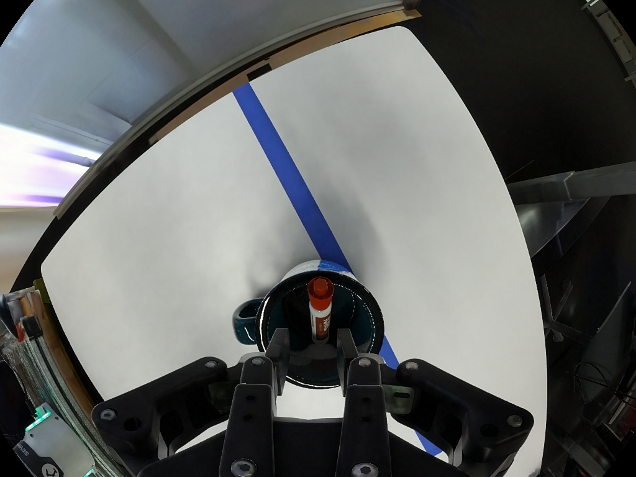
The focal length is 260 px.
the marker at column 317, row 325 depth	209 mm
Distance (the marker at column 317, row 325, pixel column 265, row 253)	106 mm
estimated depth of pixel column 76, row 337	288 mm
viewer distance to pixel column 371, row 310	187 mm
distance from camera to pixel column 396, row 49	263 mm
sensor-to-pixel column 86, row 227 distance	278 mm
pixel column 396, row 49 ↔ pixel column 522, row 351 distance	480 mm
